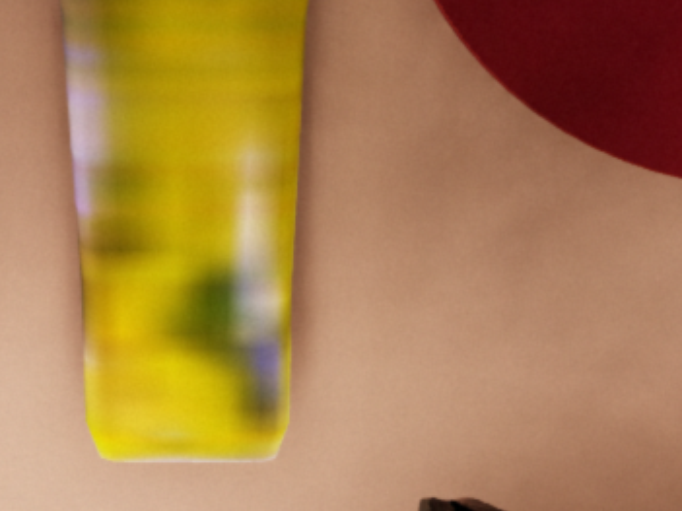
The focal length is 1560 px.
Q: I need to know which of the surface at 475,265 and the small yellow strip at 146,12 is farther from the camera.
A: the surface at 475,265
Q: What's the distance between the surface at 640,311 and the small yellow strip at 146,12 in inches? Round it.
A: 3 inches
Q: How far are the surface at 96,391 and the surface at 579,391 from each other in inches? Round it.
A: 2 inches
Q: Estimate, in the real 3D scene, the distance from the surface at 109,352 to the surface at 358,292. Report lengths in inches. Round it.
A: 1 inch
Q: Length of the straight line joining the surface at 475,265 and the surface at 416,426 in inches? Round it.
A: 1 inch
Q: How far is the surface at 109,352 from me, looking through this camera in inches? Round it.
A: 7 inches
Q: Where along the depth axis is the surface at 358,292, counting from the camera in inches? Round it.
A: 7 inches
Q: Find the depth of the surface at 640,311. Report lengths in inches. Round it.
A: 7 inches
